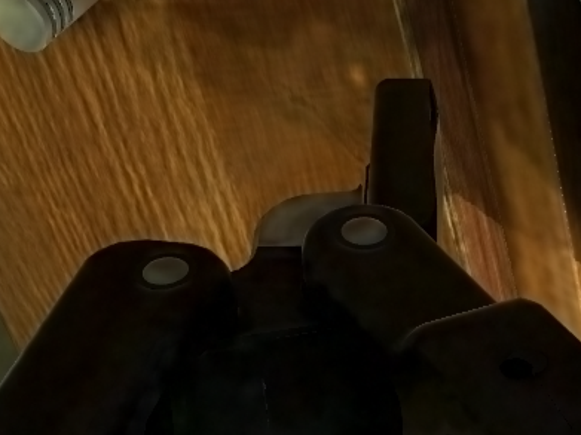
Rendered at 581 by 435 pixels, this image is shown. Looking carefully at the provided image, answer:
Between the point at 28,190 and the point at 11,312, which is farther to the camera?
the point at 11,312

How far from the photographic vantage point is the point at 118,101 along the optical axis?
0.760 feet

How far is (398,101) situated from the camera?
15.3 centimetres

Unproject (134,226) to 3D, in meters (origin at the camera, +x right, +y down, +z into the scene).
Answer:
(-0.030, 0.002, 0.253)

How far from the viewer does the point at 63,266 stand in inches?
10.78

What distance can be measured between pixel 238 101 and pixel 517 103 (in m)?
0.05

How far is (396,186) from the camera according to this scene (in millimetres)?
135

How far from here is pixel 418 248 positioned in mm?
118

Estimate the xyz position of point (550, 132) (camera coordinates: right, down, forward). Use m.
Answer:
(0.043, -0.014, 0.210)

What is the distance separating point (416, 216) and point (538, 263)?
10.6 cm

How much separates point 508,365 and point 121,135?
15.2 centimetres

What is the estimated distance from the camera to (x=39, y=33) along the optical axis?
204 millimetres

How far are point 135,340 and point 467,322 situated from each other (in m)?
0.03

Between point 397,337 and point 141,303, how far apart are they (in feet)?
0.08

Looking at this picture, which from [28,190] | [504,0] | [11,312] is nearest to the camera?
[504,0]

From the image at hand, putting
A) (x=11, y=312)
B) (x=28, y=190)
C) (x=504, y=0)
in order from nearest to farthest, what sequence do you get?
1. (x=504, y=0)
2. (x=28, y=190)
3. (x=11, y=312)

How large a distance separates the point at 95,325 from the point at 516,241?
131mm

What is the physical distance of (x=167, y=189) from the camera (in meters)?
0.24

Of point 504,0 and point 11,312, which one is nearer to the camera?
point 504,0

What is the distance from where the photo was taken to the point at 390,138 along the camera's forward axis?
0.475ft

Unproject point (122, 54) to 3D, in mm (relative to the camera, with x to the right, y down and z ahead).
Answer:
(-29, -28, 223)

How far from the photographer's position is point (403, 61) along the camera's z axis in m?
0.19
